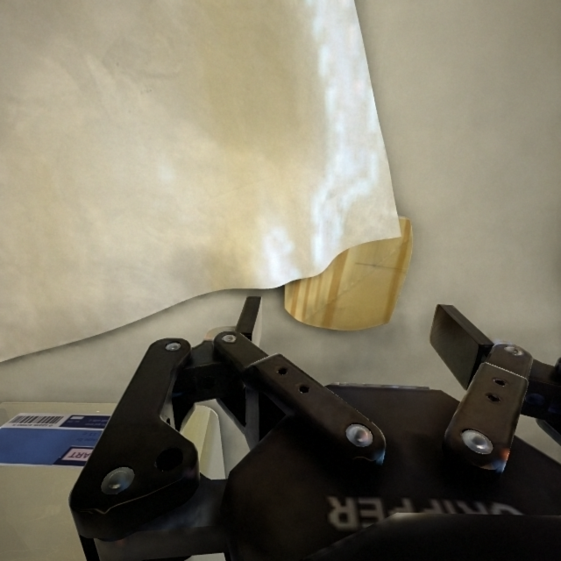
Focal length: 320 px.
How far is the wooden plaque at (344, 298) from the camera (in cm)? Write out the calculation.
True size ~ 6.6 cm
Edges: (303, 323), (410, 259)
Size in the image = sqrt((410 - 303)**2 + (323 - 259)**2) = 125 px
Depth = focal length * true size / size in the image = 320 * 6.6 / 125 = 16.9 cm
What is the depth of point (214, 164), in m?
0.16
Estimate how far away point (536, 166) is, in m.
0.15
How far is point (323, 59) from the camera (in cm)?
12.8
